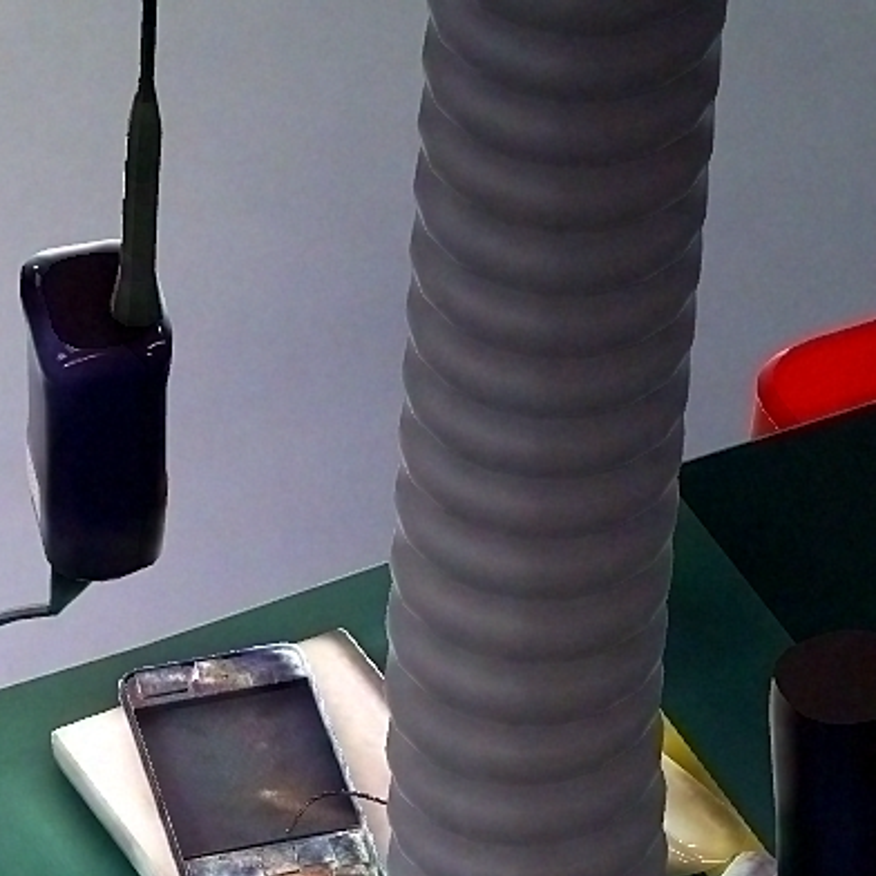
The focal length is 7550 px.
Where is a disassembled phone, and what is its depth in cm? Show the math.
Pixel: (242, 863)
Endpoints: (163, 831), (348, 769)
Size in the image = sqrt((348 - 163)**2 + (831 - 769)**2) = 195 px
Actual size ~ 7.8 cm
Depth = focal length * actual size / size in the image = 7550 * 7.8 / 195 = 302.0 cm
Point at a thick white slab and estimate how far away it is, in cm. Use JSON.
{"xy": [119, 805], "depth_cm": 292.8}
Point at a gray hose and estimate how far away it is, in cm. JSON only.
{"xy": [503, 591], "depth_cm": 211.2}
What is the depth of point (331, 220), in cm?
446.9
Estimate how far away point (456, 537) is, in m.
2.11
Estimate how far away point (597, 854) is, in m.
2.18
